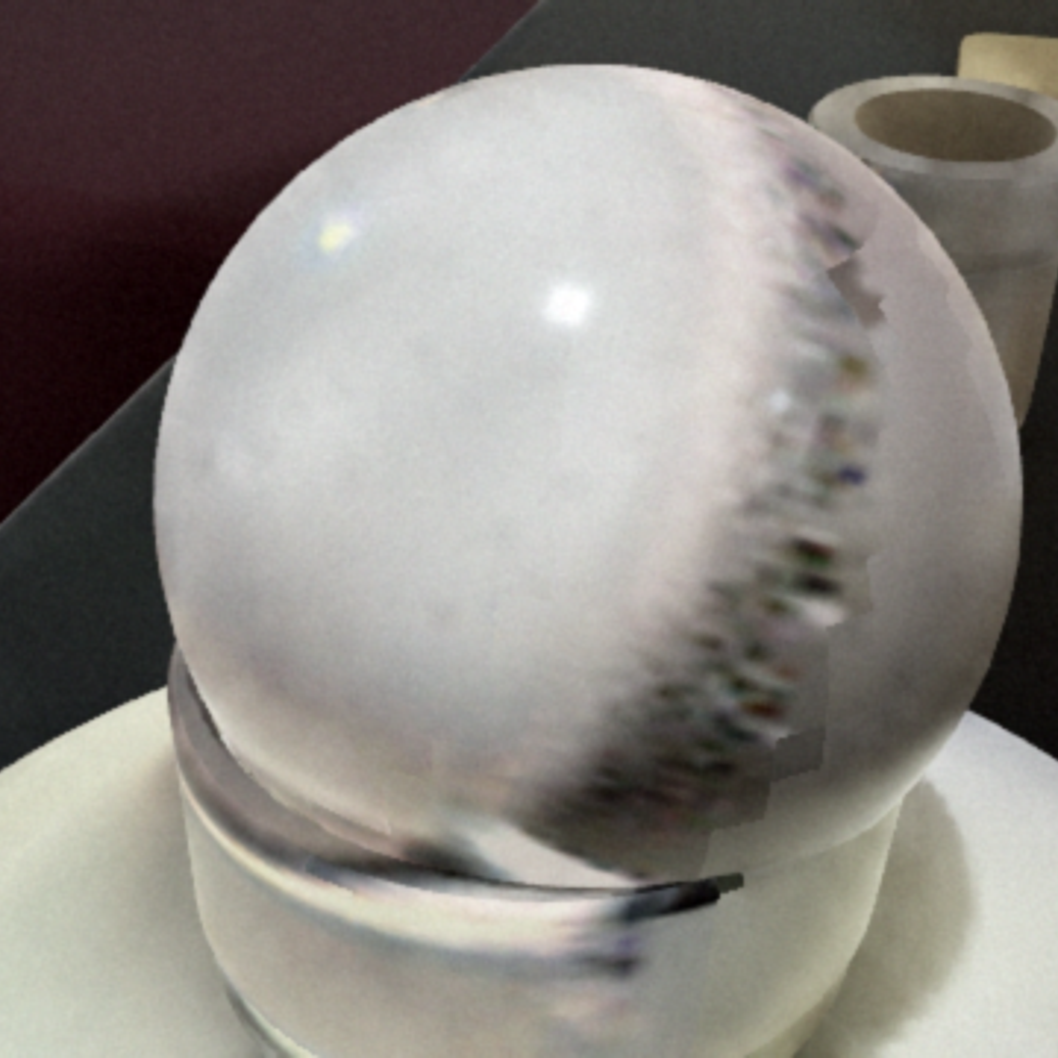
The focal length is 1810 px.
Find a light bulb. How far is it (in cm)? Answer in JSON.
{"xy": [427, 565], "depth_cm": 9.8}
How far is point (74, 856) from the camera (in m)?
0.15
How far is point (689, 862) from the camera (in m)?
0.11
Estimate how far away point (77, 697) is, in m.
0.22
